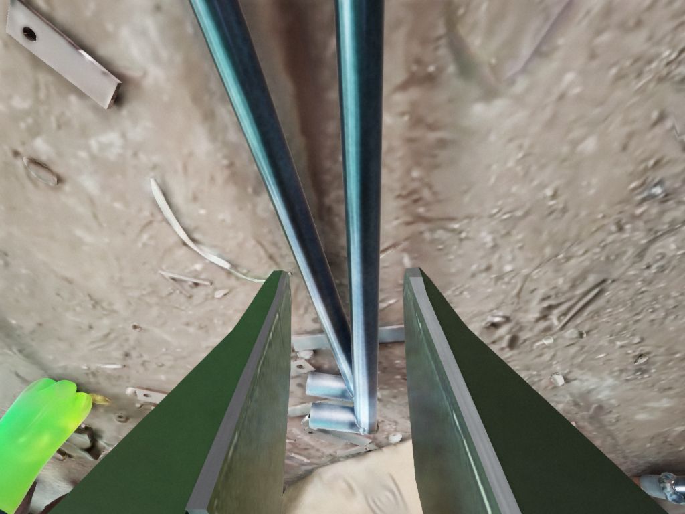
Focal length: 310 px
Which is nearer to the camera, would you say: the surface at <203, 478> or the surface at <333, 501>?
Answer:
the surface at <203, 478>
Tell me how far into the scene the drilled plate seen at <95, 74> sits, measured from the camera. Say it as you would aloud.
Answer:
one hundred fifty-four millimetres
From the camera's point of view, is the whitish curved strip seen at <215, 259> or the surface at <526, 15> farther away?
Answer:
the whitish curved strip seen at <215, 259>
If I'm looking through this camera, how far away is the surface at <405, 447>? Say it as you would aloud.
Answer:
three hundred twenty-nine millimetres
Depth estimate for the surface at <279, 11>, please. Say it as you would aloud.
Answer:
one hundred thirty-five millimetres
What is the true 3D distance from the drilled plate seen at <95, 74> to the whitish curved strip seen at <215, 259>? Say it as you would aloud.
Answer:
one hundred fourteen millimetres
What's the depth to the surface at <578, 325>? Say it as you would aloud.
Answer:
two hundred twenty-seven millimetres
